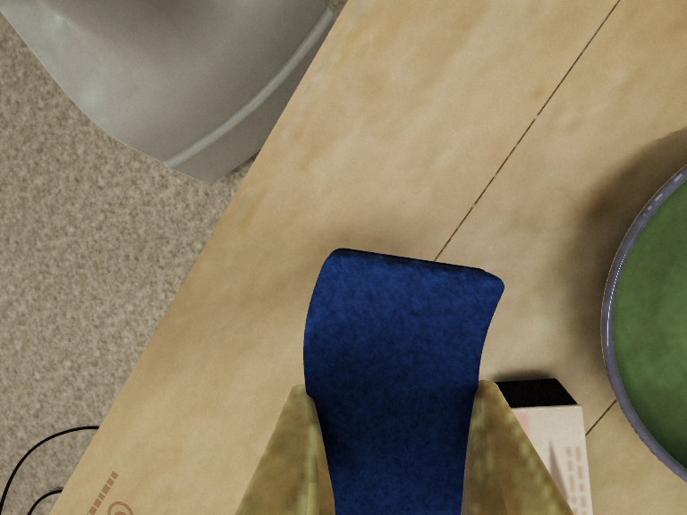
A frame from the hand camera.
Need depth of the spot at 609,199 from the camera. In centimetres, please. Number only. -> 20
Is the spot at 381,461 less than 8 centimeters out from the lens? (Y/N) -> N
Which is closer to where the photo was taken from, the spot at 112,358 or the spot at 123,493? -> spot at 123,493
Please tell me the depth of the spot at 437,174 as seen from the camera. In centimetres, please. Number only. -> 23
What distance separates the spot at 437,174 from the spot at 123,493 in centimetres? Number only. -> 37
